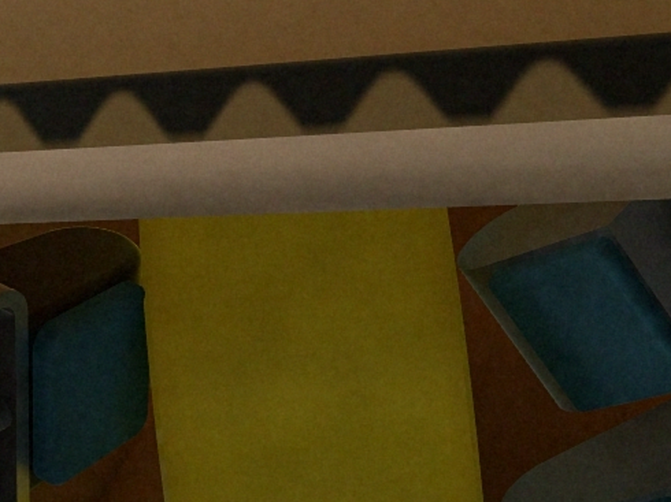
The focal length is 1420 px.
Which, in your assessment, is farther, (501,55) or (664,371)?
(664,371)

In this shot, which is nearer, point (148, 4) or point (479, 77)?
point (479, 77)

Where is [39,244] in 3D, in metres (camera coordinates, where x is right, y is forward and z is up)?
(-0.037, 0.178, 0.001)

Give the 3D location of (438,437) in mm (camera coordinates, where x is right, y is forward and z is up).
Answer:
(12, 172, -22)

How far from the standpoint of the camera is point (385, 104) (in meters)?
0.06

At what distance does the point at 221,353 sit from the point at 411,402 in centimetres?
2.4

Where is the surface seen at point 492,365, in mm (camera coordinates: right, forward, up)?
(35, 320, -25)

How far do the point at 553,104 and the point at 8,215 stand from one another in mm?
75

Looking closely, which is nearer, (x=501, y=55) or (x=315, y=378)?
(x=501, y=55)

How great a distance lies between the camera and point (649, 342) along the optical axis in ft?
0.56

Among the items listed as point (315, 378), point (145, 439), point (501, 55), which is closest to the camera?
point (501, 55)

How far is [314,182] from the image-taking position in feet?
0.28

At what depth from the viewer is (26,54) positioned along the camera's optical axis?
173 millimetres

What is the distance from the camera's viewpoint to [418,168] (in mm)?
77

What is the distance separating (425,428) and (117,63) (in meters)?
0.06

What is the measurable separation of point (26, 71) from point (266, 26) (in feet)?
0.10

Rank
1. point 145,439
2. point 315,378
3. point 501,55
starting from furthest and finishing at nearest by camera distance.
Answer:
point 145,439 → point 315,378 → point 501,55

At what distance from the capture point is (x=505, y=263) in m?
0.18

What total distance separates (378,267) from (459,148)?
0.11m

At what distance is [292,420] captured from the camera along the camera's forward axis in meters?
0.17

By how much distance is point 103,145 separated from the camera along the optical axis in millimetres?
60

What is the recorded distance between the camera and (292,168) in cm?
7.5
